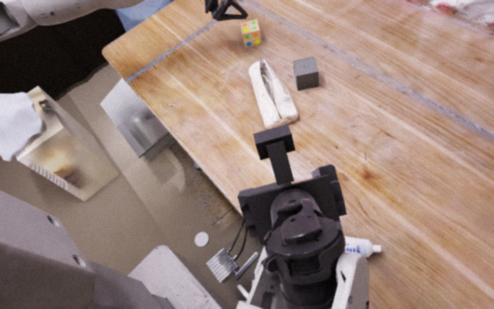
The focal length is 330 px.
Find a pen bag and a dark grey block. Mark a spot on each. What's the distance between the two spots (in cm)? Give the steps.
Pen bag: pixel (268, 96), depth ≈ 77.5 cm
Dark grey block: pixel (304, 73), depth ≈ 77.5 cm
Offset in the image plane ≈ 10.1 cm
Depth offset = 77.5 − 77.5 = 0.0 cm
Straight-line distance = √(offset in the image plane² + depth offset²) = √(10.1² + 0.0²) = 10.1 cm
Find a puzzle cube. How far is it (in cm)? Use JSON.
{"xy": [249, 26], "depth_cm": 91.1}
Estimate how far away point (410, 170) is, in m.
0.656
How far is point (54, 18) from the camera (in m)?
0.743
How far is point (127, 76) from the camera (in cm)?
98.9
